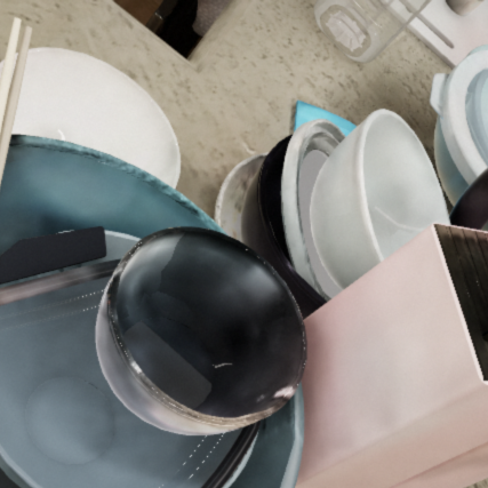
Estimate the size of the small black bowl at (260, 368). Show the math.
Actual size ≈ 11.1 cm
Opposite edges: (96, 330), (306, 330)
Size in pixels = 306 - 96 = 210 px
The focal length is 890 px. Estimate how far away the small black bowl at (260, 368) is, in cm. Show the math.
Depth = focal length · actual size / size in pixels = 890 · 11.1 / 210 = 47.0 cm
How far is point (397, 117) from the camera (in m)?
0.64
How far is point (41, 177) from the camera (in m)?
0.49
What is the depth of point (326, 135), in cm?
64.5
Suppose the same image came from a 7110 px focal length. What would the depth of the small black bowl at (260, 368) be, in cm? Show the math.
Depth = focal length · actual size / size in pixels = 7110 · 11.1 / 210 = 375.8 cm
